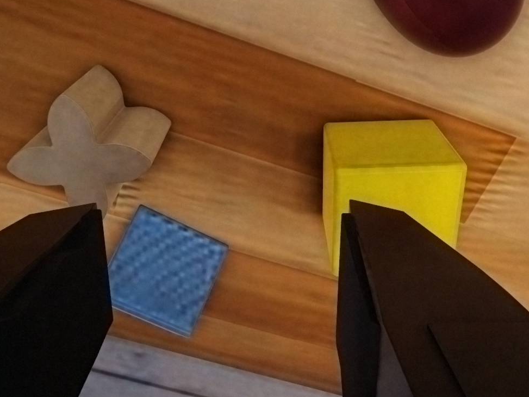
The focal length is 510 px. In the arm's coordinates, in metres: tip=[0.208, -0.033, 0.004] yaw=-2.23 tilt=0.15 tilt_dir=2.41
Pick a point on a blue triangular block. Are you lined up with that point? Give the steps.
Blue triangular block: at (162, 283)
Spot straight below the gripper: (239, 134)
Gap right in the picture ≈ -0.021 m
Gap up in the picture ≈ -0.039 m
Picture right, in the arm's axes = (cos(yaw), sin(yaw)) = (cos(-2.23), sin(-2.23)) = (-0.612, -0.790)
Picture up, in the arm's axes = (-sin(yaw), cos(yaw)) = (0.790, -0.612)
Move = gap right * picture right + gap up * picture up = -0.021 * (-0.612, -0.790) + (-0.039) * (0.790, -0.612) = (-0.018, 0.040) m
Target = tip + move = (0.208, -0.033) + (-0.018, 0.040) = (0.190, 0.007) m
Distance to move = sqrt((-0.018)^2 + 0.040^2) = 0.044 m
Lined up (within 0.02 m)? 0.044 >= 0.02, so no
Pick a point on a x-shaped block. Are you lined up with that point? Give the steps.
X-shaped block: at (77, 146)
Spot straight below the gripper: (239, 134)
Gap right in the picture ≈ -0.034 m
Gap up in the picture ≈ 0.008 m (as if seen from straight overhead; perspective puts the point's pixel below the landing spot)
Picture right, in the arm's axes = (cos(yaw), sin(yaw)) = (cos(-2.23), sin(-2.23)) = (-0.612, -0.790)
Picture up, in the arm's axes = (-sin(yaw), cos(yaw)) = (0.790, -0.612)
Move = gap right * picture right + gap up * picture up = -0.034 * (-0.612, -0.790) + 0.008 * (0.790, -0.612) = (0.027, 0.022) m
Target = tip + move = (0.208, -0.033) + (0.027, 0.022) = (0.235, -0.011) m
Distance to move = sqrt(0.027^2 + 0.022^2) = 0.035 m
Lined up (within 0.02 m)? 0.035 >= 0.02, so no
